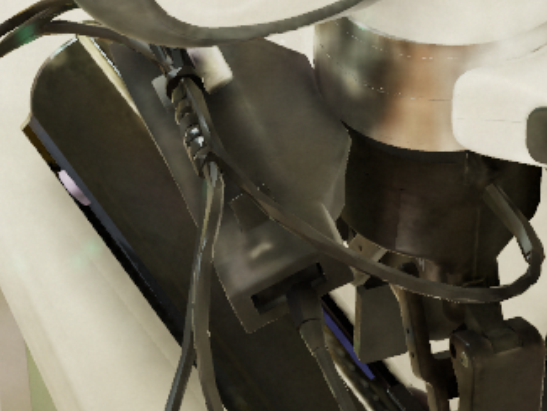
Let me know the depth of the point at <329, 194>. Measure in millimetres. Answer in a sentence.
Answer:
It's roughly 958 millimetres from the lens.
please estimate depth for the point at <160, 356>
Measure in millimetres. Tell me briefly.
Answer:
Depth: 1418 millimetres.
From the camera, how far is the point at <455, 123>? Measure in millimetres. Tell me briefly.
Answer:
Approximately 963 millimetres.
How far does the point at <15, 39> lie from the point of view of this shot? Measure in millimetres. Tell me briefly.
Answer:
Around 1080 millimetres.
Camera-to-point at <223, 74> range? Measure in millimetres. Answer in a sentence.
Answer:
I'd estimate 995 millimetres.
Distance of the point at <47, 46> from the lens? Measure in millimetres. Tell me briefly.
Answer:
Maybe 1603 millimetres.
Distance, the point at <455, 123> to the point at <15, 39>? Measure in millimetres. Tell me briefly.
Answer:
Straight line: 196 millimetres.
